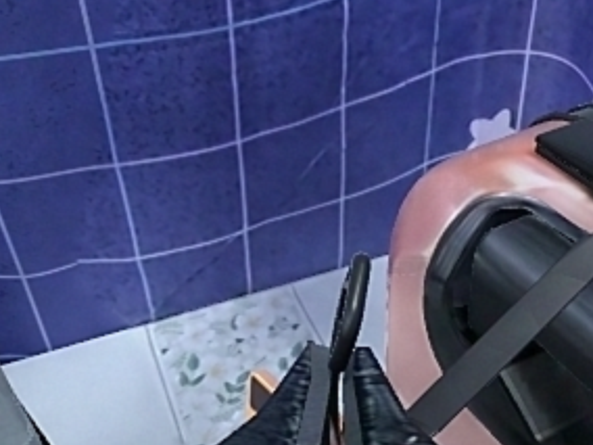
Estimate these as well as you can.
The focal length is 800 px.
How much distance separates the camera from the spot at (585, 107)? Roughly is fine.

around 13 inches

Report the depth value at the spot at (452, 297). Roughly is fine.

around 11 inches

Which is farther from the spot the photo was taken from, the spot at (577, 352) or the spot at (264, 443)?

the spot at (577, 352)

Say the depth of the spot at (466, 241). Roughly is fine.

around 11 inches

Of the spot at (447, 391) and the spot at (462, 301), which lies nearer to the camera?

the spot at (447, 391)

